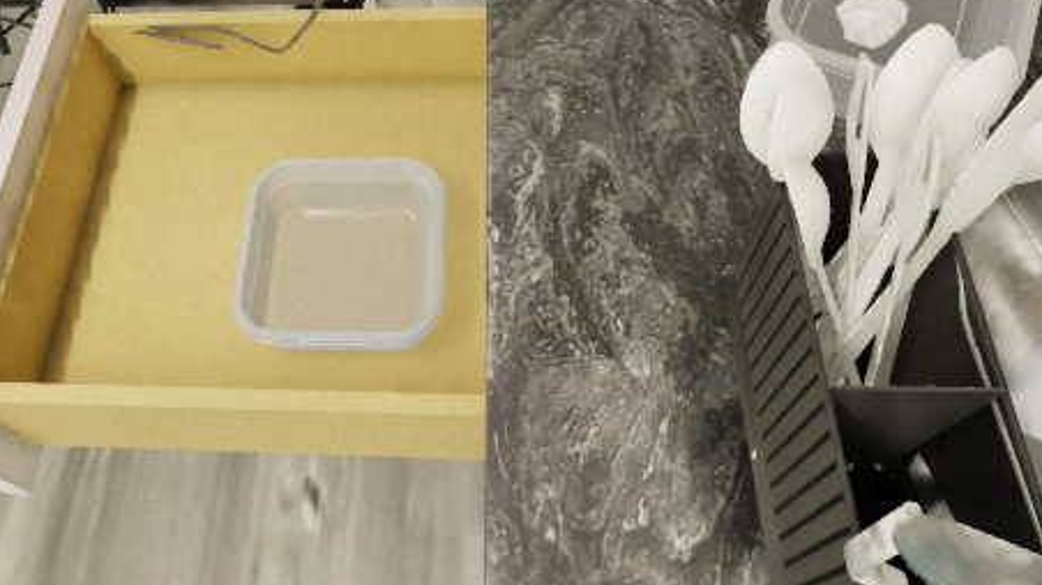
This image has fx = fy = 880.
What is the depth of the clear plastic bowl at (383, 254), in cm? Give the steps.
True size: about 14.9 cm
Opposite edges: (239, 254), (444, 254)
Apparent size = 444 - 239 = 205 px
Distance = focal length * true size / apparent size = 880 * 14.9 / 205 = 64.0 cm
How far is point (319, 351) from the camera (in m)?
0.66
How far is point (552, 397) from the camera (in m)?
0.47
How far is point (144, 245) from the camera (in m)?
0.72
